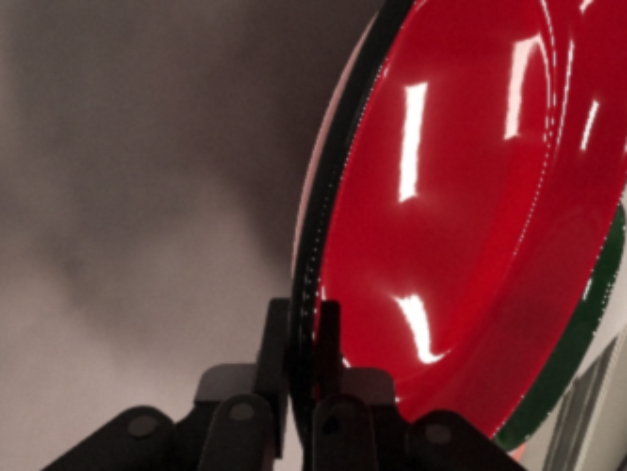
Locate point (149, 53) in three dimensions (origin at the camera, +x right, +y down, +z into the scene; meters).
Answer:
(-0.045, -0.050, 0.158)

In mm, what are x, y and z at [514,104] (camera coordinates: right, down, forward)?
(89, -57, 243)

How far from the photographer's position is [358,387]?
0.127 metres

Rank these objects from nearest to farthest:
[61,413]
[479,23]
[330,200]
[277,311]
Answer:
[330,200], [277,311], [61,413], [479,23]

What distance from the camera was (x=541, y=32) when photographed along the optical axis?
0.783 ft

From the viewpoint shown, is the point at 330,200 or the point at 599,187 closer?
the point at 330,200

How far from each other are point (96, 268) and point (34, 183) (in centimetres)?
3.2

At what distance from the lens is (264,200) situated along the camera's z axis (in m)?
0.208

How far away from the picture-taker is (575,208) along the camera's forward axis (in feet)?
0.987

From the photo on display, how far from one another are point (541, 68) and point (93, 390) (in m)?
0.225

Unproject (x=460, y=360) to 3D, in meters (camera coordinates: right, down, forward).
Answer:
(0.074, 0.063, 0.278)

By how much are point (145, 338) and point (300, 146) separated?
8.8 cm

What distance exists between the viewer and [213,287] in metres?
0.205

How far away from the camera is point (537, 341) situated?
0.296m

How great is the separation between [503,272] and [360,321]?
121 millimetres

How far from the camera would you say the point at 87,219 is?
162 millimetres

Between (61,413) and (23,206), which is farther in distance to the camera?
(61,413)

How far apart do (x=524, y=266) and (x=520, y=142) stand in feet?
0.253

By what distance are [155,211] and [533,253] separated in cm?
21.3

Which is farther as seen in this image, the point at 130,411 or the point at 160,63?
the point at 160,63

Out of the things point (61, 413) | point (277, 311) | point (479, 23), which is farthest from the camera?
point (479, 23)

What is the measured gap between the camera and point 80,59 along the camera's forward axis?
0.146m

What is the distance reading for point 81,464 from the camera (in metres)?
0.104
